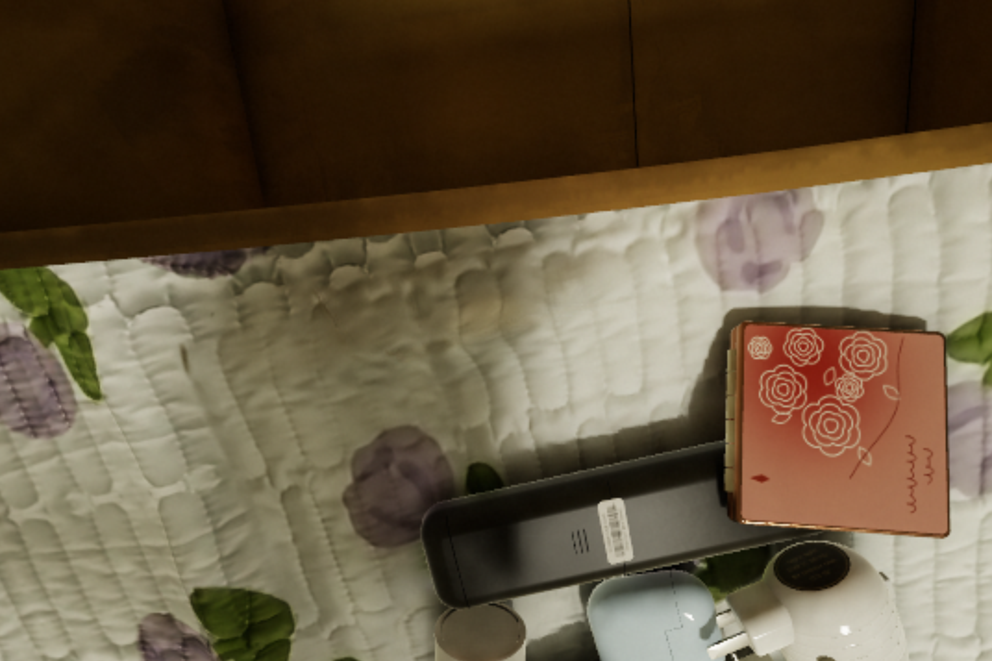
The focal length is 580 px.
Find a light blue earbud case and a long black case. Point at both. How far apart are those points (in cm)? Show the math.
Light blue earbud case: pixel (661, 624), depth ≈ 22.7 cm
Long black case: pixel (622, 502), depth ≈ 20.6 cm
Gap in the image plane ≈ 5.6 cm
Depth gap = 22.7 − 20.6 = 2.1 cm
Straight-line distance = √(gap in the image plane² + depth gap²) = √(5.6² + 2.1²) = 6.0 cm
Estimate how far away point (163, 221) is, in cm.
8.5
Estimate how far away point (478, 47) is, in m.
0.176
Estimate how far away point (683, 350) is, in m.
0.215
